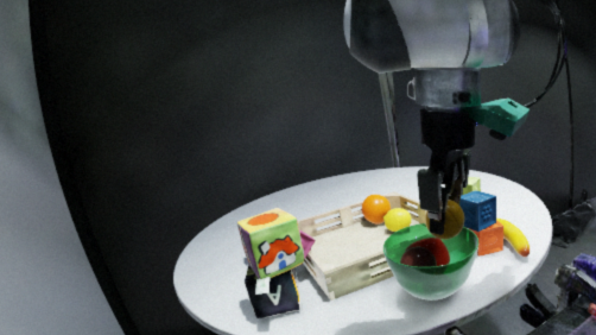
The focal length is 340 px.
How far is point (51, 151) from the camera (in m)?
1.010
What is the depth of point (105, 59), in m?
1.109
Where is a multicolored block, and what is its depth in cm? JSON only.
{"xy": [271, 241], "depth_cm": 48.8}
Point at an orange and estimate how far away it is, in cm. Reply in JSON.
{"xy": [373, 215], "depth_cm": 78.7}
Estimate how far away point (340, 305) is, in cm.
54.2
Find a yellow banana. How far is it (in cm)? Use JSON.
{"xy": [508, 233], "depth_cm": 59.1}
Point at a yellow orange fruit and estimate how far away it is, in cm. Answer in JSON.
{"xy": [455, 226], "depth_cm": 45.5}
